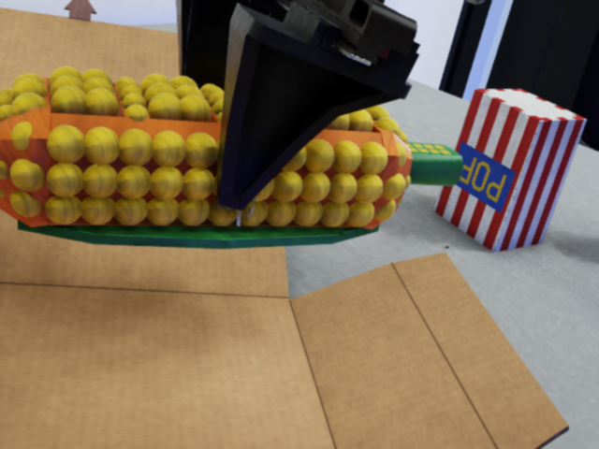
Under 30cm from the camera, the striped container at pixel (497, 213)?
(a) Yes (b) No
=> b
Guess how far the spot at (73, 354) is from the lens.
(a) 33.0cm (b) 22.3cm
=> a
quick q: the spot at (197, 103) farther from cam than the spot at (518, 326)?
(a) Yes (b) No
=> b
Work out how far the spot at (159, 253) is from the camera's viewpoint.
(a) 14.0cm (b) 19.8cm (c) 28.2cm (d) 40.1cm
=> d
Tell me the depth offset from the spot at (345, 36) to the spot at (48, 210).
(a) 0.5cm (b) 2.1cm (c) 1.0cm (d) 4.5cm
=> d
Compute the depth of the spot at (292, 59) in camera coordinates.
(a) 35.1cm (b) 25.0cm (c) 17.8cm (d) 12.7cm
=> b
